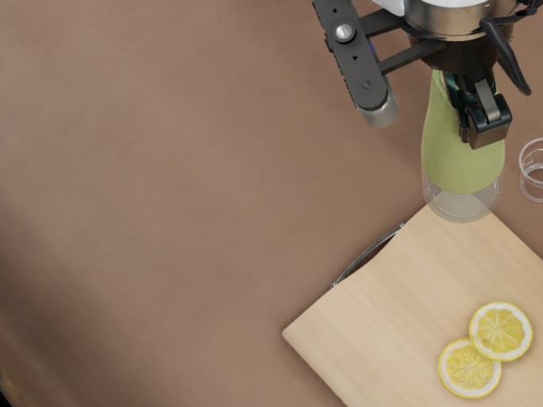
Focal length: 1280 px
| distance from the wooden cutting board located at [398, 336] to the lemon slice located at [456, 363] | 0.06 m |
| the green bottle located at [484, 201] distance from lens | 1.15 m |
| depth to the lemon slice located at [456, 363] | 1.23 m |
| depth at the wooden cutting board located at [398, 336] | 1.25 m |
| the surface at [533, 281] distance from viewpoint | 1.26 m |
